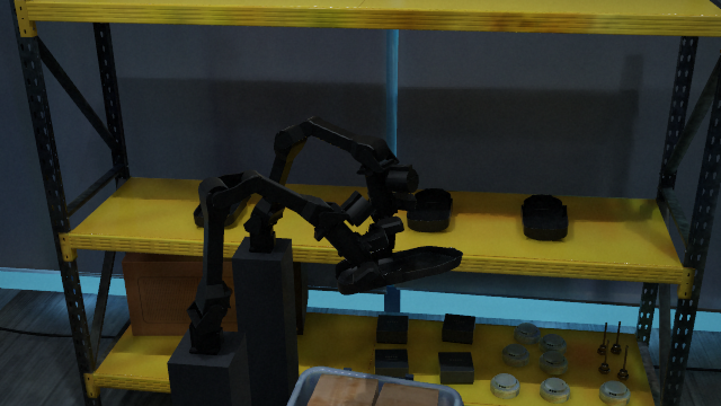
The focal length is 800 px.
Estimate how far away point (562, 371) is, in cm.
270.6
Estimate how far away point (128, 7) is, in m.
2.19
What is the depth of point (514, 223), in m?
2.55
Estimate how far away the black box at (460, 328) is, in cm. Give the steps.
True span ~ 11.3 cm
Opposite edges: (442, 327), (474, 330)
Apparent span = sqrt((474 - 442)**2 + (330 - 327)**2) = 32 px
Distance from the camera = focal length * true span / apparent span = 800 * 11.3 / 32 = 282.5 cm
